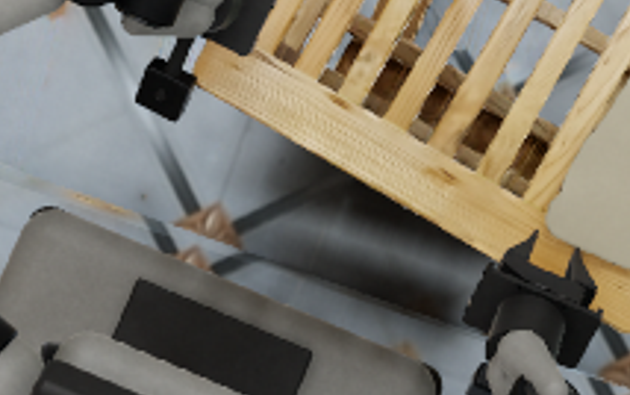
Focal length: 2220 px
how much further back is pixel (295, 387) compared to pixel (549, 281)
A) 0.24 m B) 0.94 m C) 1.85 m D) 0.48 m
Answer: D) 0.48 m
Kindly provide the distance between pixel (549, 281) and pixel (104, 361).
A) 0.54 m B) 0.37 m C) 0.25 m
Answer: B) 0.37 m
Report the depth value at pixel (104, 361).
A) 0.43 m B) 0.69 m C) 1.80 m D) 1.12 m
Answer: C) 1.80 m
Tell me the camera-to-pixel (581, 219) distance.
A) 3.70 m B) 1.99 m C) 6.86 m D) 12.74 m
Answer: B) 1.99 m
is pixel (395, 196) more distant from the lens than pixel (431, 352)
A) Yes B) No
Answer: B) No
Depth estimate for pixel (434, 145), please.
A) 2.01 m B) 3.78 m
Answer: A) 2.01 m
